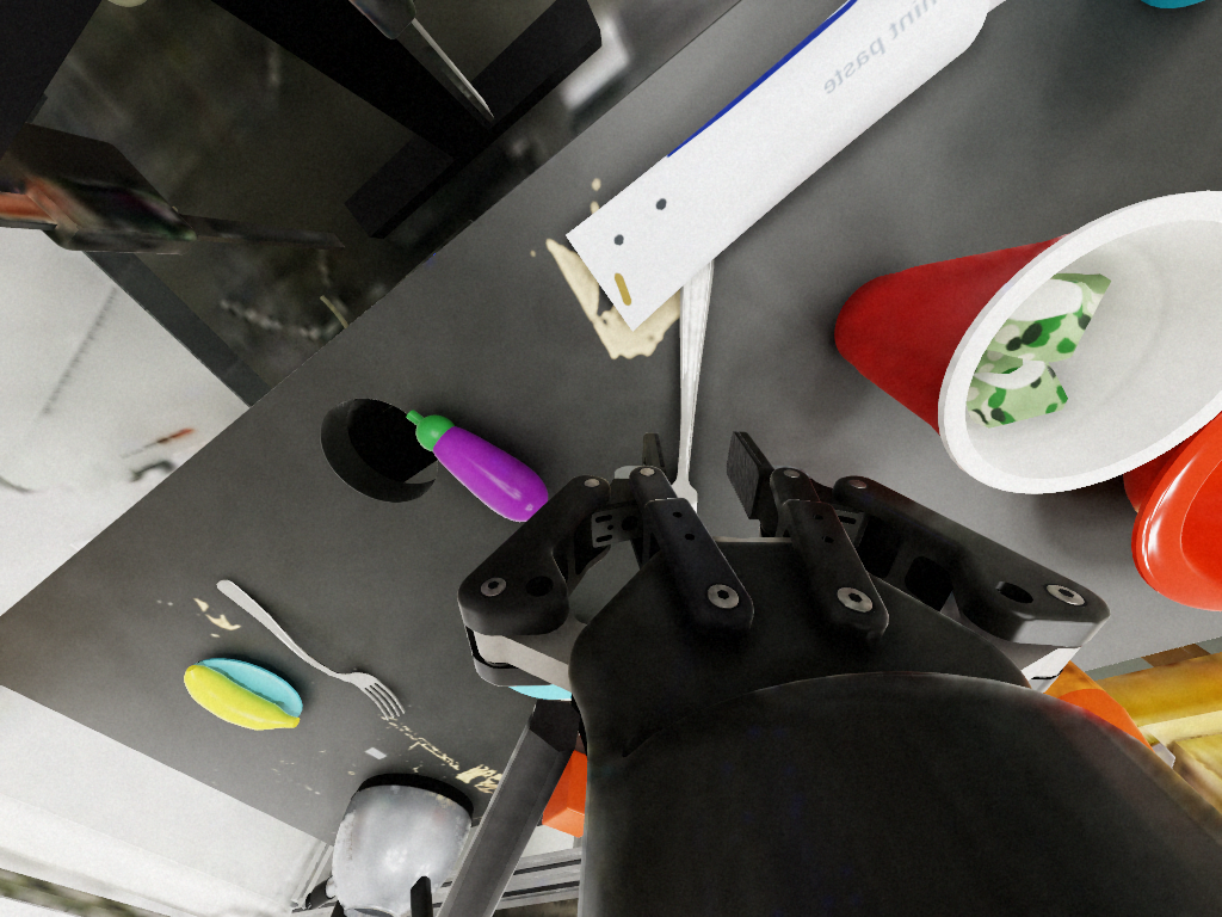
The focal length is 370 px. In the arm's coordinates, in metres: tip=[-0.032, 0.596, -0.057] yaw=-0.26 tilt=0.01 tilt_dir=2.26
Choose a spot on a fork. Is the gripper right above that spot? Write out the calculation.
Fork: pixel (689, 370)
Where the gripper would land: (681, 419)
Offset right in the image ≈ 0.003 m
Offset up in the image ≈ 0.026 m
Image right, in the arm's axes = (cos(yaw), sin(yaw)) = (cos(-0.26), sin(-0.26)) = (0.966, -0.257)
Image up, in the arm's axes = (-sin(yaw), cos(yaw)) = (0.257, 0.966)
Move = offset right × image right + offset up × image up = 0.003 × (0.966, -0.257) + 0.026 × (0.257, 0.966) = (0.010, 0.024) m
New position = tip + move = (-0.032, 0.596) + (0.010, 0.024) = (-0.022, 0.620) m
Length of the move = √(0.010² + 0.024²) = 0.026 m
Lined up (within 0.02 m)? 0.026 ≥ 0.02, so no
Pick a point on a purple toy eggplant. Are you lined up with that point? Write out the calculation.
Purple toy eggplant: pixel (498, 477)
Where the gripper would land: (681, 419)
Offset right in the image ≈ -0.100 m
Offset up in the image ≈ -0.029 m
Image right, in the arm's axes = (cos(yaw), sin(yaw)) = (cos(-0.26), sin(-0.26)) = (0.966, -0.257)
Image up, in the arm's axes = (-sin(yaw), cos(yaw)) = (0.257, 0.966)
Move = offset right × image right + offset up × image up = -0.100 × (0.966, -0.257) + (-0.029) × (0.257, 0.966) = (-0.104, -0.002) m
New position = tip + move = (-0.032, 0.596) + (-0.104, -0.002) = (-0.136, 0.594) m
Length of the move = √((-0.104)² + (-0.002)²) = 0.104 m
Lined up (within 0.02 m)? 0.104 ≥ 0.02, so no
